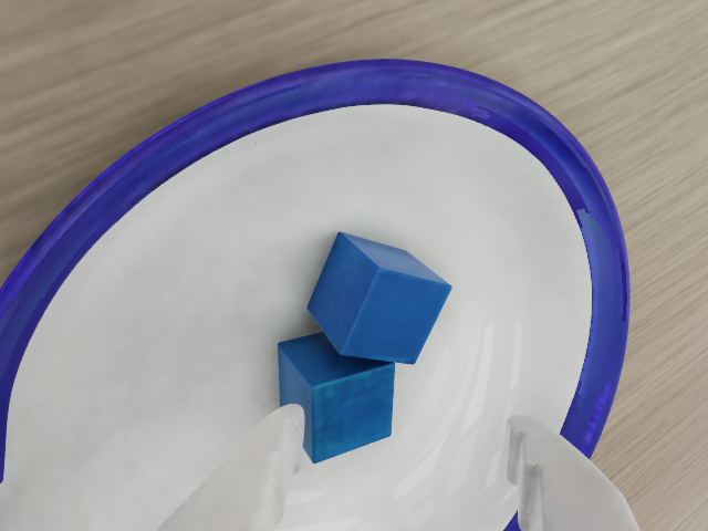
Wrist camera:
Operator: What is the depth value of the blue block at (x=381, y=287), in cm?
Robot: around 9.8 cm
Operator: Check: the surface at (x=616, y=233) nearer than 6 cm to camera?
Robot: no
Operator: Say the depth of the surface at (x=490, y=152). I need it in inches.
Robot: around 4.1 in
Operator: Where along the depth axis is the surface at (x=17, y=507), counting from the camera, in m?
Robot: around 0.080 m
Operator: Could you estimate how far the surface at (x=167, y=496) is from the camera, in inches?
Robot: around 4.4 in
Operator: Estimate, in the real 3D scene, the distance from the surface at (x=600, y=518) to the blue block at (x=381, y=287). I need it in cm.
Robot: around 5.0 cm
